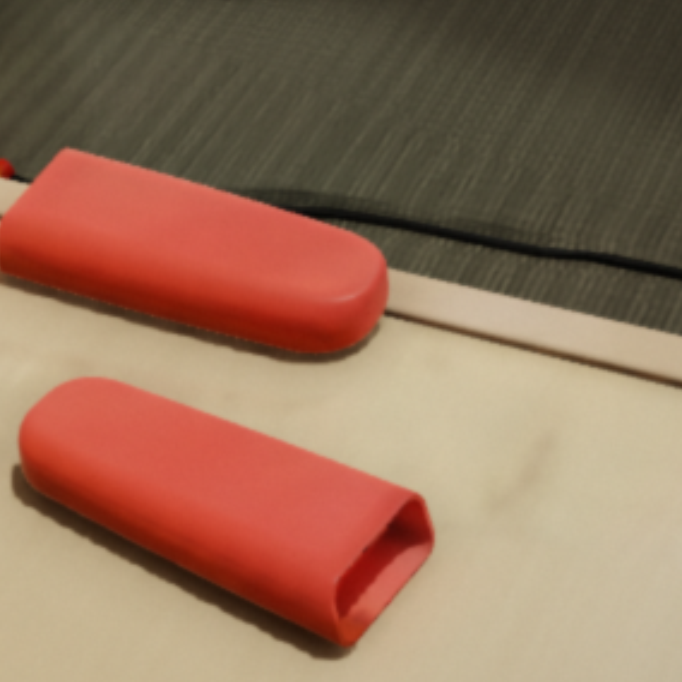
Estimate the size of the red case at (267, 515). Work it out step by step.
True size: about 10.9 cm
Edges: (36, 403), (407, 583)
Size in the image = sqrt((407 - 36)^2 + (583 - 403)^2) = 412 px
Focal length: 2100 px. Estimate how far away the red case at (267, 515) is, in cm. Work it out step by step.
Distance = focal length * true size / size in the image = 2100 * 10.9 / 412 = 55.6 cm
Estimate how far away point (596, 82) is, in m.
1.929
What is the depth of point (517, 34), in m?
2.011
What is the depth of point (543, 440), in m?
0.547
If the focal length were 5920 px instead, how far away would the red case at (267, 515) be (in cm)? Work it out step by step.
Distance = focal length * true size / size in the image = 5920 * 10.9 / 412 = 156.6 cm
